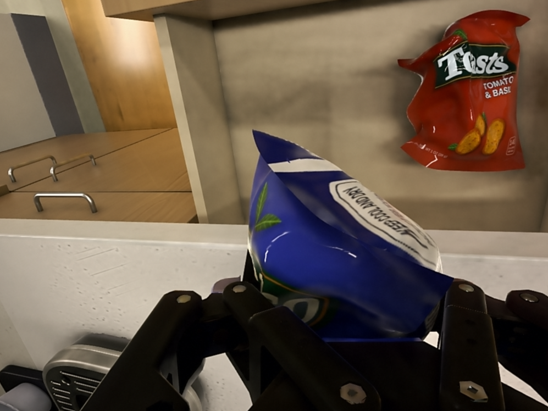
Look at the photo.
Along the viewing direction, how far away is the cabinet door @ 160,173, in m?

0.629 metres.

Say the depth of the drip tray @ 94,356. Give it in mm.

351 millimetres.

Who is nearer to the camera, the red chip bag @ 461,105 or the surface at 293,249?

The surface at 293,249.

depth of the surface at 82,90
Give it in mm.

1267 millimetres.

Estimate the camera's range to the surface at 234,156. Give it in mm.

435 millimetres.

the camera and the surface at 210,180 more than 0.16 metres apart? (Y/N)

Y.

